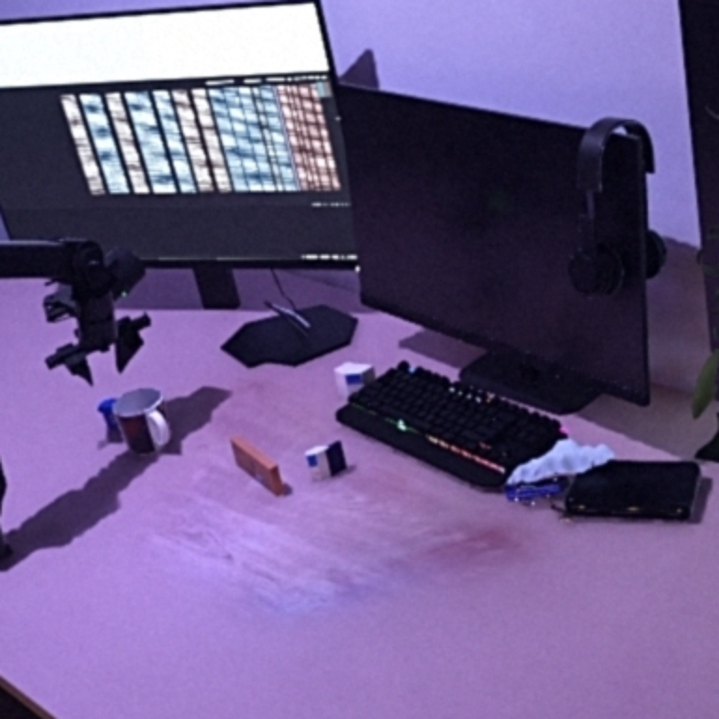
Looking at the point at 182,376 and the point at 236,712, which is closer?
the point at 236,712

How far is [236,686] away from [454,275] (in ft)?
2.305

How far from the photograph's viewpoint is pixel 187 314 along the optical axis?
2615 millimetres

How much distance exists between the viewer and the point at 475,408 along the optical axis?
80.69 inches

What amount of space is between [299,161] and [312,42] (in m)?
0.213

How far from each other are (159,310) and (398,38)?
771mm

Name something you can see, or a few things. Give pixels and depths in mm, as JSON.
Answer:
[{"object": "white crumpled tissue", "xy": [555, 462], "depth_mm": 1874}, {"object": "black headphones", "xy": [602, 281], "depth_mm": 1760}, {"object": "black keyboard", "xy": [473, 437], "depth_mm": 1982}]

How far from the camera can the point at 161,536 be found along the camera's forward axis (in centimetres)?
198.4

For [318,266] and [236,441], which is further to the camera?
[318,266]

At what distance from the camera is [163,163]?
2413mm

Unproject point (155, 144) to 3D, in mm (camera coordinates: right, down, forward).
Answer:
(-342, -363, 2398)

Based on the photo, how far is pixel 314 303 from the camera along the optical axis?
2.552 metres

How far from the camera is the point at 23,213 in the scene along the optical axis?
259.8 centimetres

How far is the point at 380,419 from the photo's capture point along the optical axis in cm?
211.2

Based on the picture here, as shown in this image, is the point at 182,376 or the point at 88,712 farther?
the point at 182,376

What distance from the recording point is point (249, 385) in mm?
2324

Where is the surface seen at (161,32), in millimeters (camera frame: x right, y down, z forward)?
(-317, -525, 2273)

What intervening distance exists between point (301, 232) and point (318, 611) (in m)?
0.809
